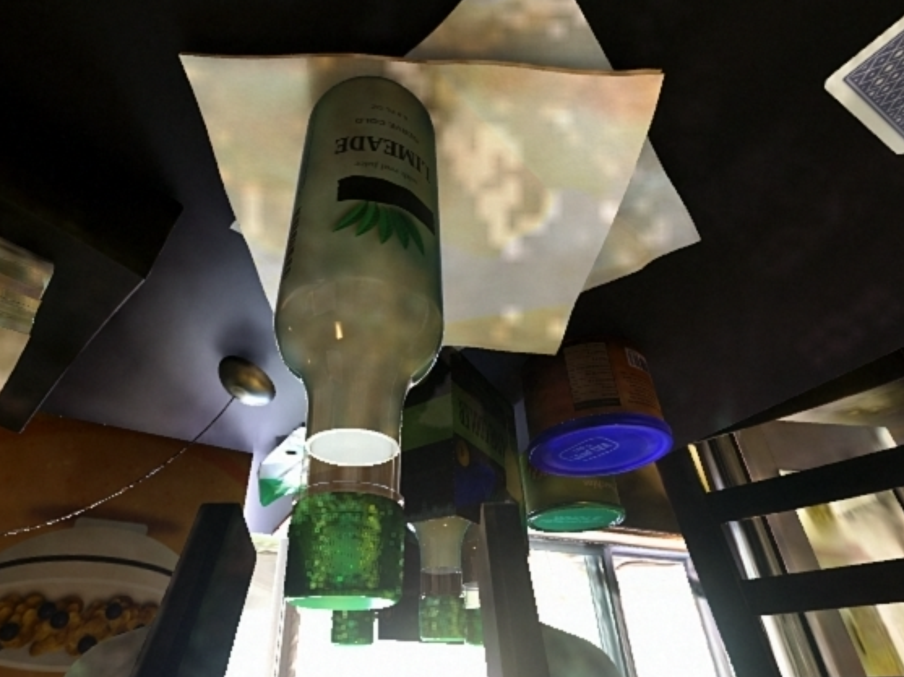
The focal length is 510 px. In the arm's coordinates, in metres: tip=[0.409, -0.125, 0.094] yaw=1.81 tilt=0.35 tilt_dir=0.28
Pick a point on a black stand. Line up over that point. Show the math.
Black stand: pixel (62, 211)
Going straight down, the gripper lands at: (368, 443)
Offset right in the image ≈ -0.122 m
Offset up in the image ≈ -0.019 m, after correcting for the viewing angle (in raw pixels, the point is above the landing spot)
Image right, in the arm's axes = (cos(yaw), sin(yaw)) = (cos(1.81), sin(1.81)) = (-0.237, 0.972)
Image up, in the arm's axes = (-sin(yaw), cos(yaw)) = (-0.972, -0.237)
Move = offset right × image right + offset up × image up = -0.122 × (-0.237, 0.972) + (-0.019) × (-0.972, -0.237) = (0.047, -0.114) m
Target = tip + move = (0.409, -0.125) + (0.047, -0.114) = (0.456, -0.239) m
Distance to move = √(0.047² + (-0.114)²) = 0.123 m
Already lined up (within 0.02 m)? 0.123 ≥ 0.02, so no
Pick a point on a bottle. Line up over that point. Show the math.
Bottle: pixel (357, 184)
Going straight down, the gripper lands at: (368, 443)
Offset right in the image ≈ -0.004 m
Offset up in the image ≈ 0.022 m
Image right, in the arm's axes = (cos(yaw), sin(yaw)) = (cos(1.81), sin(1.81)) = (-0.237, 0.972)
Image up, in the arm's axes = (-sin(yaw), cos(yaw)) = (-0.972, -0.237)
Move = offset right × image right + offset up × image up = -0.004 × (-0.237, 0.972) + 0.022 × (-0.972, -0.237) = (-0.020, -0.009) m
Target = tip + move = (0.409, -0.125) + (-0.020, -0.009) = (0.389, -0.134) m
Distance to move = √((-0.020)² + (-0.009)²) = 0.022 m
Already lined up (within 0.02 m)? 0.022 ≥ 0.02, so no
